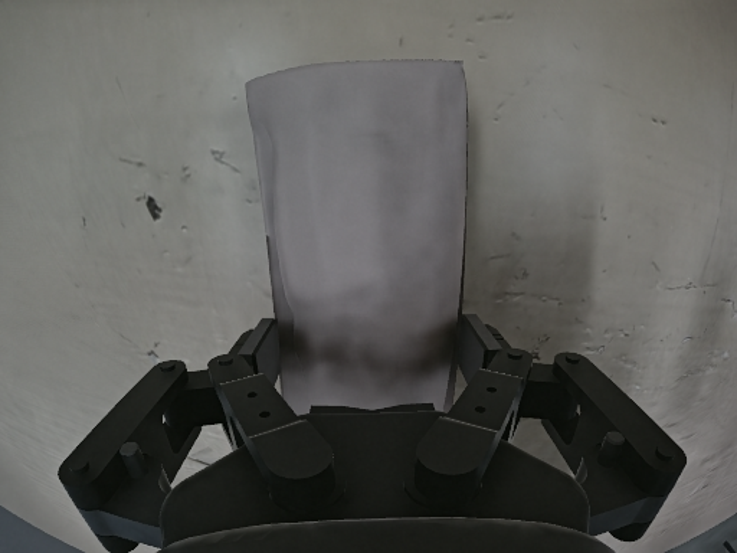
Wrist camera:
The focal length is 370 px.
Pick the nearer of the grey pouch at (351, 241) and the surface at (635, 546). the grey pouch at (351, 241)
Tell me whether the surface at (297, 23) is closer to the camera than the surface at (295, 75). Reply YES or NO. NO
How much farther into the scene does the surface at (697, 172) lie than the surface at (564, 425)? 80 millimetres
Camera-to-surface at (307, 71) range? 114 millimetres
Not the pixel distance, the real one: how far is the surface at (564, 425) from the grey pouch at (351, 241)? 96 millimetres
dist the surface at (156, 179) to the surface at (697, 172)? 354 millimetres
